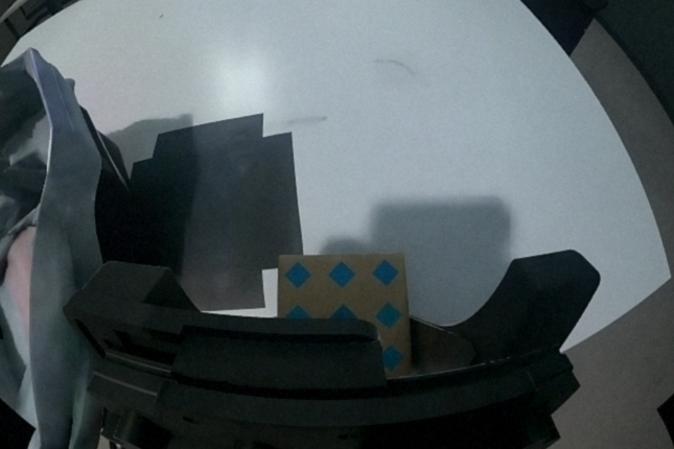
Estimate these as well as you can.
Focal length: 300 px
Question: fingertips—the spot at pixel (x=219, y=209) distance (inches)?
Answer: ~4.6in

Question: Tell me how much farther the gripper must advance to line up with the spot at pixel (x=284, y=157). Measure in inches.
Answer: ~4.0in

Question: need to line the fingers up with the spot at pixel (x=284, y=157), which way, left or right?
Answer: left

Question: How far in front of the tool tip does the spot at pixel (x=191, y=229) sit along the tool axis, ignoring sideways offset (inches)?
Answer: ~2.3in

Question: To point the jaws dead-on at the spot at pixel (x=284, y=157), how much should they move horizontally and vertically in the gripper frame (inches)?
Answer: 1.6in to the left, 2.3in up

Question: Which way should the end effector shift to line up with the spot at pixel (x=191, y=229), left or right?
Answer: left

